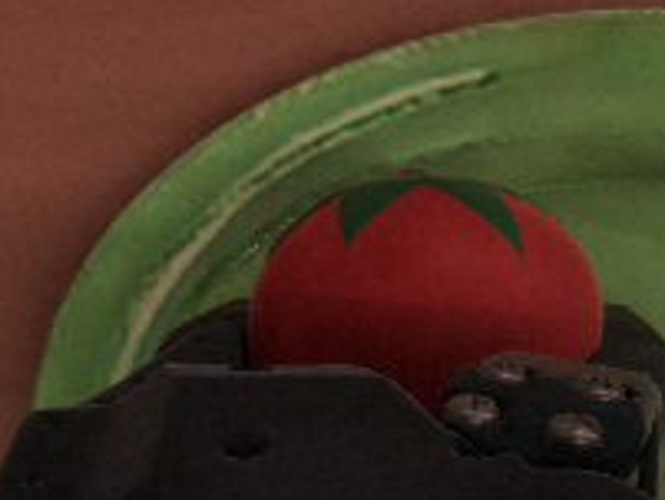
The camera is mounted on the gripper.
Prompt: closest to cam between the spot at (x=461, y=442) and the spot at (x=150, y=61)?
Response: The spot at (x=461, y=442)

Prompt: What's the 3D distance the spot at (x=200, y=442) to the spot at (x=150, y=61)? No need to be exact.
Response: 7 inches

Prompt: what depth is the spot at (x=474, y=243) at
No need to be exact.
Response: 6 inches

